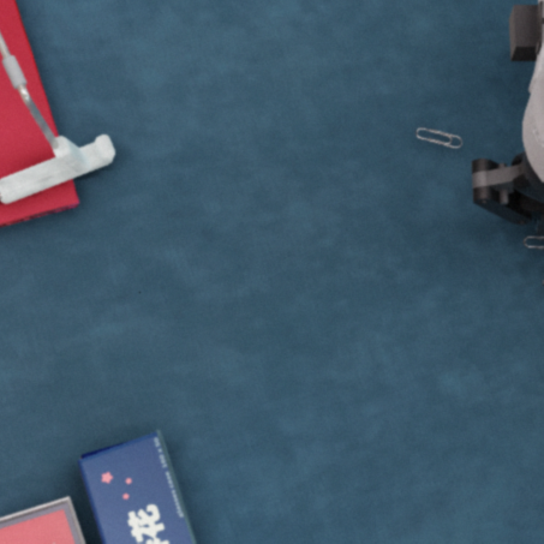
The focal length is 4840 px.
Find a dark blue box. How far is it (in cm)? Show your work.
Location: (127, 491)
Edge pixels: (93, 513), (178, 486)
Apparent size = √((178 − 93)² + (513 − 486)²) = 89 px
Real size ≈ 5.2 cm
Distance = focal length × real size / apparent size = 4840 × 5.2 / 89 = 282.8 cm
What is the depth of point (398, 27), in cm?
292.7
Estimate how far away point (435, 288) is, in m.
2.87
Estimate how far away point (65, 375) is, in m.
2.85
